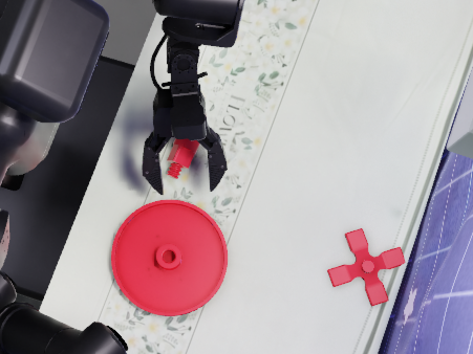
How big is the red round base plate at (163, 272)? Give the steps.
True span ≈ 19.8 cm
Opposite edges: (169, 200), (169, 316)
Apparent span = 316 − 200 = 116 px
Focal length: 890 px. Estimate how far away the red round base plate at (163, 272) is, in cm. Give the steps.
Distance = focal length × true span / apparent span = 890 × 19.8 / 116 = 151.9 cm
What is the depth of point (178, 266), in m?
1.508
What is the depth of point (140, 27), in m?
2.382
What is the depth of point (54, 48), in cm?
97.3
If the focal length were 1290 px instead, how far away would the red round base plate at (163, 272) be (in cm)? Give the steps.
Distance = focal length × true span / apparent span = 1290 × 19.8 / 116 = 220.2 cm
